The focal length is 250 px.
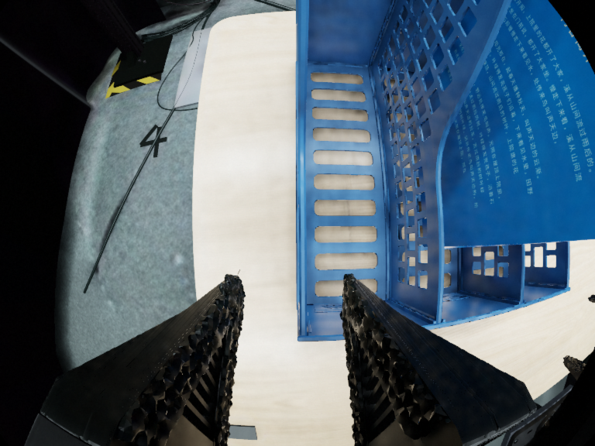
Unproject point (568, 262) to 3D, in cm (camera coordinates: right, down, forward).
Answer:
(24.7, 3.6, 13.1)

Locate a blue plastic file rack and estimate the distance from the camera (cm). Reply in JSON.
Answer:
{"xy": [328, 39], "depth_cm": 20.1}

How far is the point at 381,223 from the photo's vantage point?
220 millimetres

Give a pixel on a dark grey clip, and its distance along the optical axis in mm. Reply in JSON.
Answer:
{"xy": [249, 433], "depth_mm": 199}

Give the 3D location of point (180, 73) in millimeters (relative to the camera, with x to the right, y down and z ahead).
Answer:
(-508, -649, 872)

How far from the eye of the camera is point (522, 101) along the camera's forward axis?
0.277 feet

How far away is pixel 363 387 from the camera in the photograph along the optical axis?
0.229 feet

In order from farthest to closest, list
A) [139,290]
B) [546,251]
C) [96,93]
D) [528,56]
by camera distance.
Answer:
[96,93] > [139,290] > [546,251] > [528,56]

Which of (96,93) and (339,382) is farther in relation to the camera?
(96,93)

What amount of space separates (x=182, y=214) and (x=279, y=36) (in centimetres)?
70.3

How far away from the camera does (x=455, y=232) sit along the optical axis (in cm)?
16.5

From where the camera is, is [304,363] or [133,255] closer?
[304,363]

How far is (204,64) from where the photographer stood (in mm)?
245

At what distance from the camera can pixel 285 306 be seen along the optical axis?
0.218 m

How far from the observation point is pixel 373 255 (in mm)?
223

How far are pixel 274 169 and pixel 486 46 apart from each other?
19.5 cm

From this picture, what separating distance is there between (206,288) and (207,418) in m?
0.167

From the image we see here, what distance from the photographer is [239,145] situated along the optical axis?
0.765 feet

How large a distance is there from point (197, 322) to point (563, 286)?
28.1 centimetres
